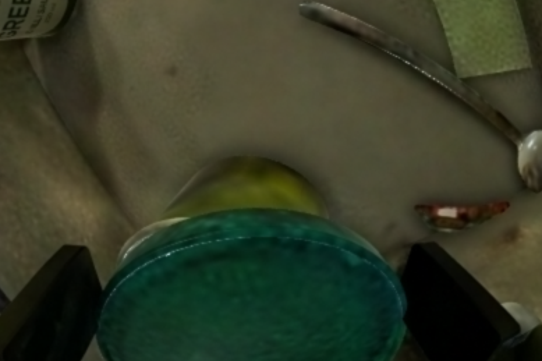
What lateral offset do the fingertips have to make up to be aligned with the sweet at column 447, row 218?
right 4.0 inches
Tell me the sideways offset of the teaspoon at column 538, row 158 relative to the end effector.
right 6.2 inches
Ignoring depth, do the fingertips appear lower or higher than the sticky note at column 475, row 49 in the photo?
lower
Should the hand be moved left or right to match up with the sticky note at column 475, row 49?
right
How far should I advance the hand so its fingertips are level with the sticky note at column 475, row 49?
1.1 inches
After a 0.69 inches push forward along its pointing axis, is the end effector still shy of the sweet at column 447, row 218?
yes
